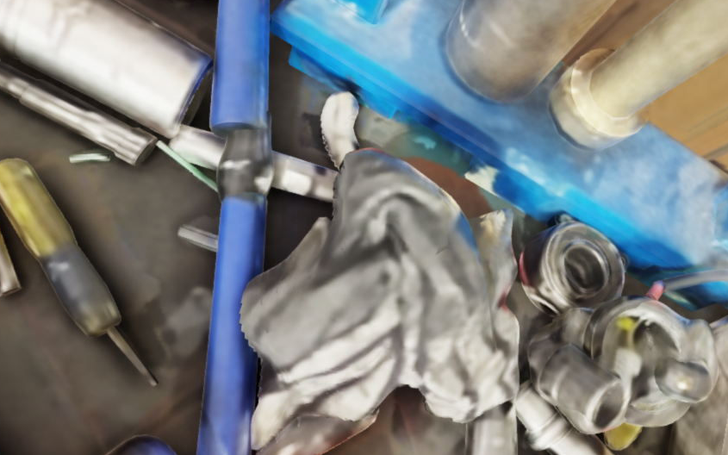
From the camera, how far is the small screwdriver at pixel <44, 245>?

Somewhere near 0.193 m.

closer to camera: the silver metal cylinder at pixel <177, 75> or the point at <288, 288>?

The point at <288, 288>.

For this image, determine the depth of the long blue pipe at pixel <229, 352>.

The depth is 0.189 m.

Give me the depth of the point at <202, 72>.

I'd estimate 0.208 m.

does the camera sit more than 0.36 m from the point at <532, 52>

no

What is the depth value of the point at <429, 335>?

That's 0.178 m.

